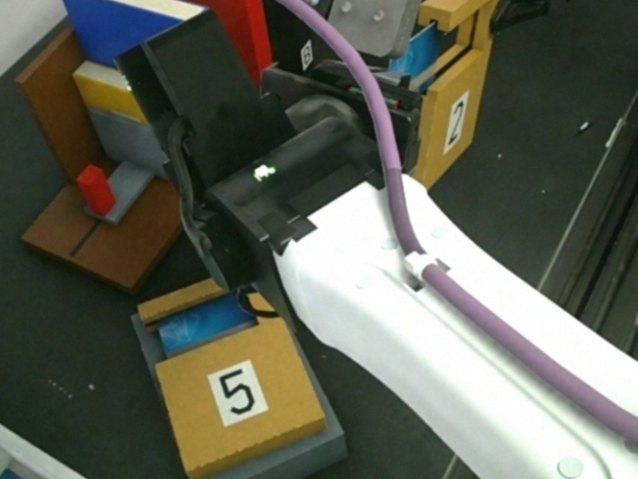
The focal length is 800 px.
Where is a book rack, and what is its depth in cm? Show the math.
Location: (135, 223)
Endpoints: (26, 106), (152, 272)
Apparent size = √((152 - 26)² + (272 - 106)²) = 208 px
Actual size ≈ 20.3 cm
Distance = focal length · actual size / apparent size = 800 · 20.3 / 208 = 78.1 cm
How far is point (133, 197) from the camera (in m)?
0.838
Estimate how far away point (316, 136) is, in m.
0.344
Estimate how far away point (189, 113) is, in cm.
36.9
